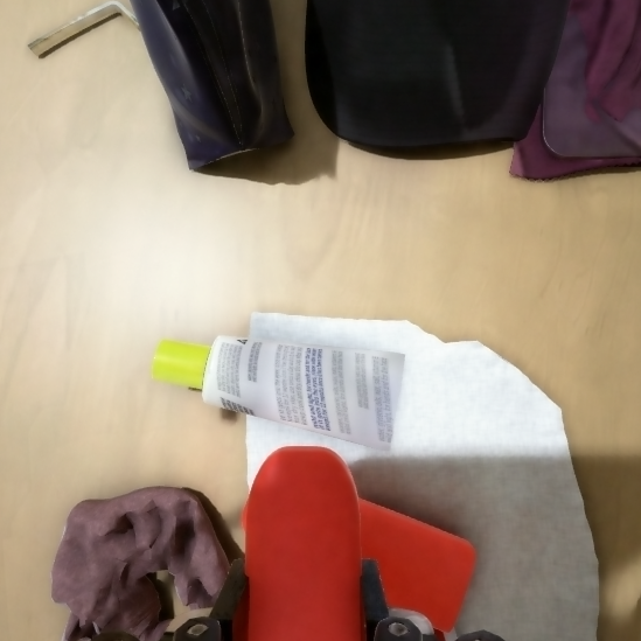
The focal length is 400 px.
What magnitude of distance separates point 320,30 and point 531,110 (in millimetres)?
130

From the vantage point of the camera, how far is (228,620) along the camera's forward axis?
10.9 centimetres

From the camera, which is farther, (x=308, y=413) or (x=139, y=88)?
(x=139, y=88)

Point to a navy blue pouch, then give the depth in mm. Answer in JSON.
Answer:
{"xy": [221, 82], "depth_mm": 171}

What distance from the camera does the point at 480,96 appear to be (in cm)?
21.9

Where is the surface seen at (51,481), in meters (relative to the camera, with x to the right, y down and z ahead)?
(-0.143, 0.086, 0.215)

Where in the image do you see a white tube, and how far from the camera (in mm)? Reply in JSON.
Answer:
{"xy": [370, 380], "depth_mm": 210}

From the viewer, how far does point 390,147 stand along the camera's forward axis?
0.738 ft

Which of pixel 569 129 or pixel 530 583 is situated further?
pixel 569 129

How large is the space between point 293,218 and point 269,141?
0.042 meters

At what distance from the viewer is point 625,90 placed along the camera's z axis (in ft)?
0.735

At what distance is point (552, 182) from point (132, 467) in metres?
0.281

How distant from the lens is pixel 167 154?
0.770ft

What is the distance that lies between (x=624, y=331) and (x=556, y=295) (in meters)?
0.041

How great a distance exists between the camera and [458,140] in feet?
0.724

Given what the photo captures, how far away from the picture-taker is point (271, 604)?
5.06 inches

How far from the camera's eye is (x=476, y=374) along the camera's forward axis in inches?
8.36

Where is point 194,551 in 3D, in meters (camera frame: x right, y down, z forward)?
(-0.061, 0.112, 0.193)
